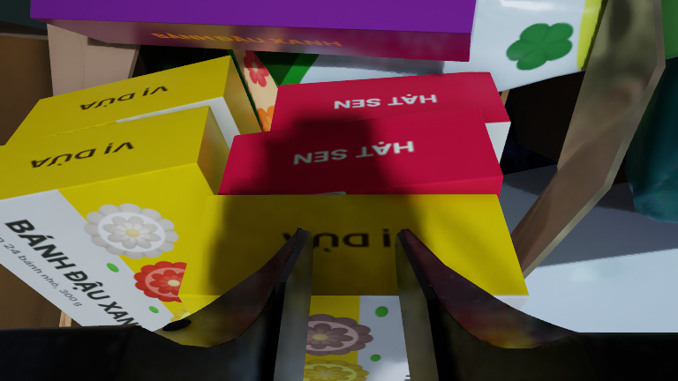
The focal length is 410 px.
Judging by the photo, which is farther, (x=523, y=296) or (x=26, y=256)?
(x=26, y=256)

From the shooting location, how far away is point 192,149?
0.672 ft

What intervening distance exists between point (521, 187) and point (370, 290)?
55.2cm

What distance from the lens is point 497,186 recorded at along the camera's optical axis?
184 millimetres

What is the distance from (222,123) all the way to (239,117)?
1.6 cm

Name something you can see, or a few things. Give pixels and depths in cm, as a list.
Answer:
- open carton (611, 97): 23.3 cm
- red product box (433, 156): 19.4 cm
- yellow product box (180, 85): 24.9 cm

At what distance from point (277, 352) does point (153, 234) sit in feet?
0.56

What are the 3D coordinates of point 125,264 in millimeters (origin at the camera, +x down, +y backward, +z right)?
(44, -245, -127)

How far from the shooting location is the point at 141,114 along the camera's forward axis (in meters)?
0.23

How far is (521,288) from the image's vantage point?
0.15 meters

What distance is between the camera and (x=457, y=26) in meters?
0.16

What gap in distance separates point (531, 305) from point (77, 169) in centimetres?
39.5

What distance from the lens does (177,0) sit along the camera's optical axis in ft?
0.65

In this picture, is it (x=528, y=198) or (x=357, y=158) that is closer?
(x=357, y=158)

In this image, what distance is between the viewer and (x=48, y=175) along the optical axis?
208 millimetres

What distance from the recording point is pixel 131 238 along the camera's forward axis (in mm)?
229

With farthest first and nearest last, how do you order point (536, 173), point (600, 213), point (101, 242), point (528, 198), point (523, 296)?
point (536, 173) → point (528, 198) → point (600, 213) → point (101, 242) → point (523, 296)

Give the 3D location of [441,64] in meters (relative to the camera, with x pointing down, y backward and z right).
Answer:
(-0.079, -0.257, 0.065)
